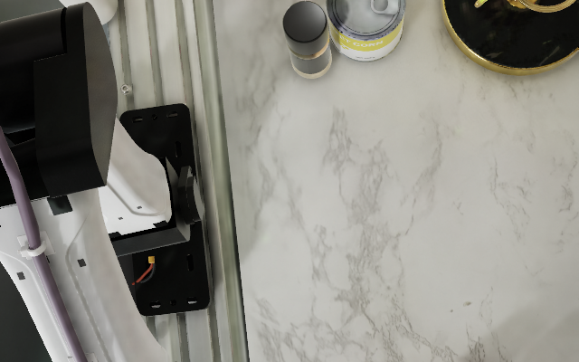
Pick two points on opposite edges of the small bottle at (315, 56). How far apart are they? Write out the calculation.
Physical size ≈ 3.8 cm
Endpoints: (292, 63), (331, 53)
Size in the image = √((331 - 292)² + (63 - 53)²) = 40 px
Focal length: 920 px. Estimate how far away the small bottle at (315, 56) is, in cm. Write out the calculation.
Depth = focal length × physical size / size in the image = 920 × 3.8 / 40 = 87.4 cm
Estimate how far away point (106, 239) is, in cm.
52.8
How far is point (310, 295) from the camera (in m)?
0.876
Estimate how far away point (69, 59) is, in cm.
48.4
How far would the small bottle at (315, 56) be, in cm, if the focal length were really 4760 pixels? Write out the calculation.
Depth = focal length × physical size / size in the image = 4760 × 3.8 / 40 = 452.2 cm
